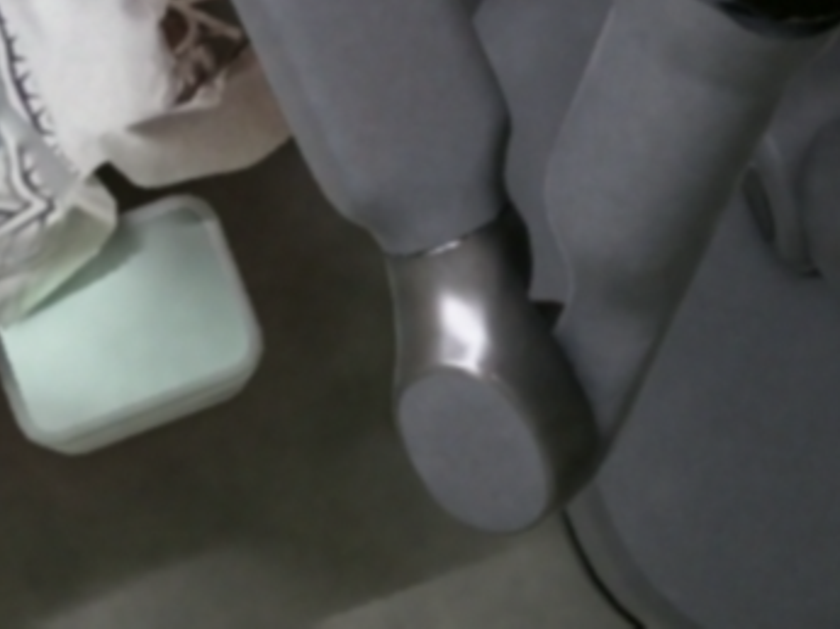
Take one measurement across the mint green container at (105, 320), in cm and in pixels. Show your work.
Physical size ~ 17.5 cm
Edges: (0, 373), (242, 280)
Apparent size = sqrt((242 - 0)**2 + (373 - 280)**2) = 259 px
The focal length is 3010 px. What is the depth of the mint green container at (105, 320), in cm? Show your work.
Distance = focal length * physical size / apparent size = 3010 * 17.5 / 259 = 203.4 cm
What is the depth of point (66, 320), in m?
2.04
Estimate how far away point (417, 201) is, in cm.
150.6
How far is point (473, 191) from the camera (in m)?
1.51
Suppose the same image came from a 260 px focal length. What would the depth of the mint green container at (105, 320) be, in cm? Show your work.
Distance = focal length * physical size / apparent size = 260 * 17.5 / 259 = 17.6 cm
